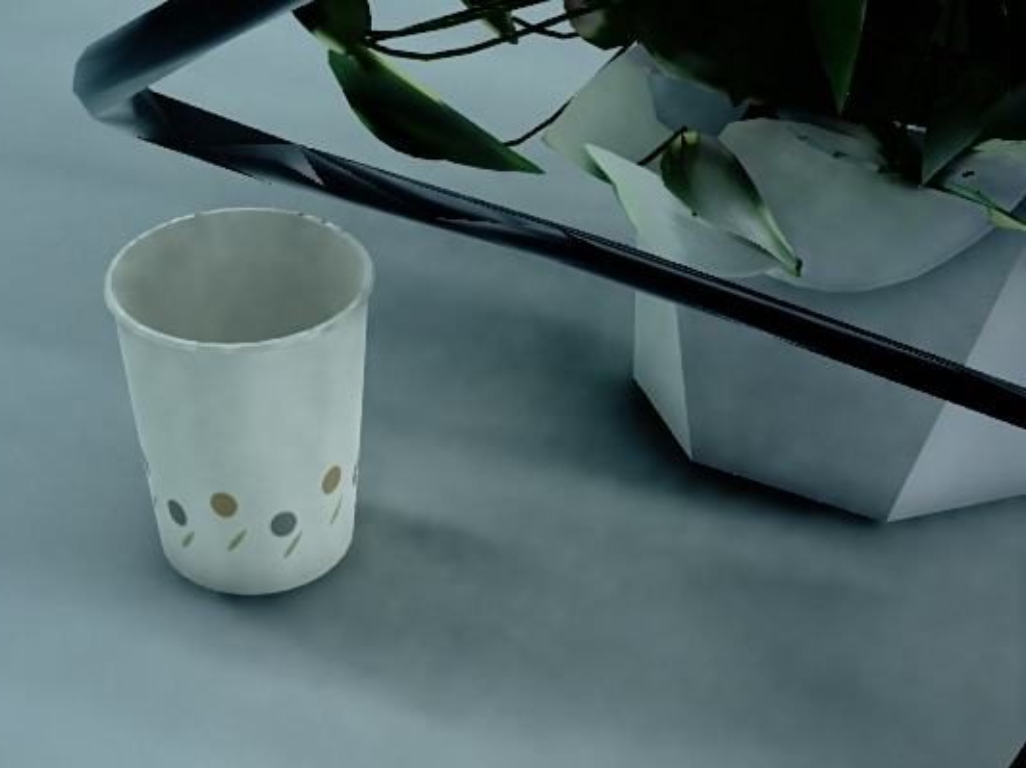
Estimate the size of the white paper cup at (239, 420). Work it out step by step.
True size ≈ 10.3 cm
Edge pixels: (239, 207), (239, 594)
Apparent size = 594 - 207 = 387 px
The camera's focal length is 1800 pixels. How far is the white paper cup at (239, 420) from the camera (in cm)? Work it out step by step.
Distance from the camera = focal length * true size / apparent size = 1800 * 10.3 / 387 = 47.9 cm
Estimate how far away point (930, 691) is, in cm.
45.2
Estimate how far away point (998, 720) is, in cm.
44.4
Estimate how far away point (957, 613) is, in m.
0.476
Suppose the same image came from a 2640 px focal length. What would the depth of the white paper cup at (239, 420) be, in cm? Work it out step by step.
Distance from the camera = focal length * true size / apparent size = 2640 * 10.3 / 387 = 70.3 cm
